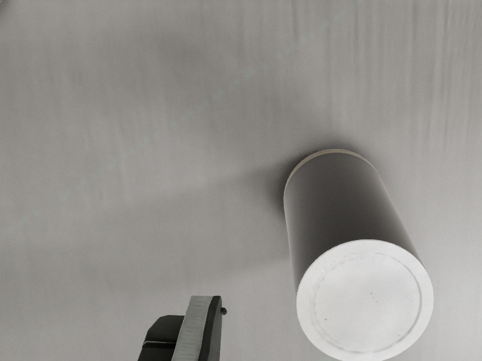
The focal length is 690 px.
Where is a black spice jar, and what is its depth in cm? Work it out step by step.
Location: (325, 191)
Edges: (287, 234), (392, 202)
Apparent size = √((392 − 287)² + (234 − 202)²) = 110 px
Actual size ≈ 3.7 cm
Distance from the camera = focal length × actual size / apparent size = 690 × 3.7 / 110 = 23.2 cm
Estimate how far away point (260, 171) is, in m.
0.28
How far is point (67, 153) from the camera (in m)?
0.27
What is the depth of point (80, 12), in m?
0.25
